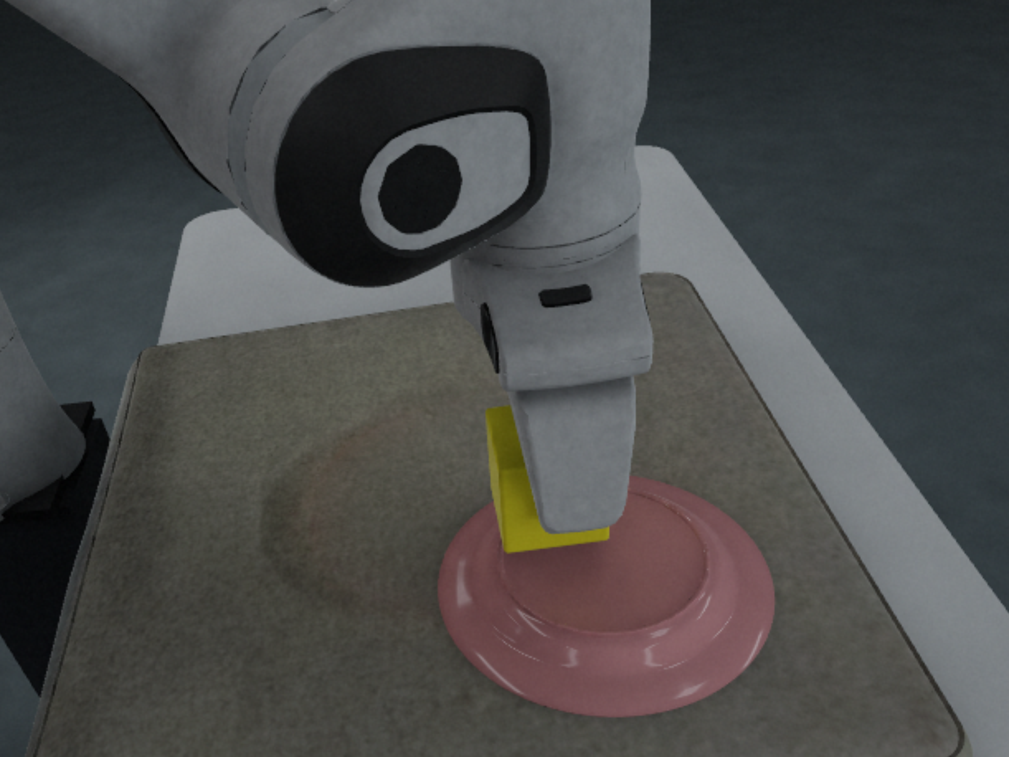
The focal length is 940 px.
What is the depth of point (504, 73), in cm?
33.1
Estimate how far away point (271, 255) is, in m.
1.072
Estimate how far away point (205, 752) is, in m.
0.526
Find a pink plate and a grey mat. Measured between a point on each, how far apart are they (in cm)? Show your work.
Pink plate: at (621, 594), depth ≈ 53.9 cm
Grey mat: at (222, 660), depth ≈ 57.4 cm
Gap across the image ≈ 23.9 cm
Depth gap = 57.4 - 53.9 = 3.5 cm
Total distance = √(gap across the image² + depth gap²) = √(23.9² + 3.5²) = 24.2 cm
